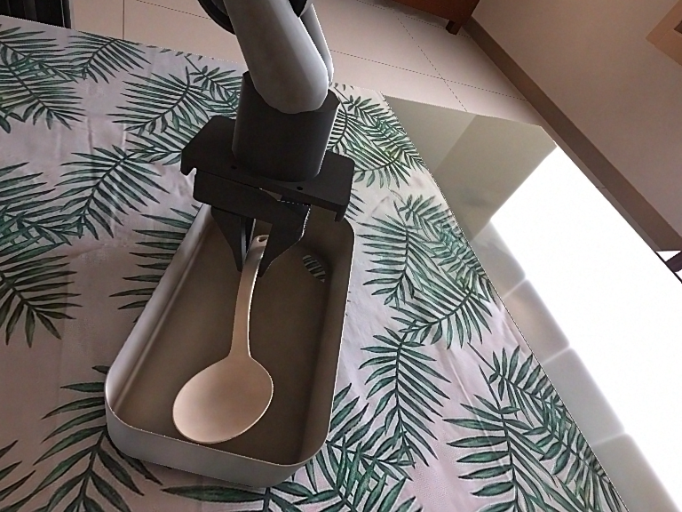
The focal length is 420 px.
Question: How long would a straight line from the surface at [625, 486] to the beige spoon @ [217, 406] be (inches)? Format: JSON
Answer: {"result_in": 14.6}

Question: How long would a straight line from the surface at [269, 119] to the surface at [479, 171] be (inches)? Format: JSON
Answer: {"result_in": 19.6}

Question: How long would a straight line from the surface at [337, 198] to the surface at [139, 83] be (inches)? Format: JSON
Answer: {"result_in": 13.8}

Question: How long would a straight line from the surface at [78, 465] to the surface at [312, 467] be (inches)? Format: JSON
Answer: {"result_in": 5.5}

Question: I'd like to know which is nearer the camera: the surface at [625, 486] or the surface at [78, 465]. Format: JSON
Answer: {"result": "surface at [78, 465]"}

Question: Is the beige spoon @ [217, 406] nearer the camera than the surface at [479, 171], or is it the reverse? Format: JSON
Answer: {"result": "beige spoon @ [217, 406]"}

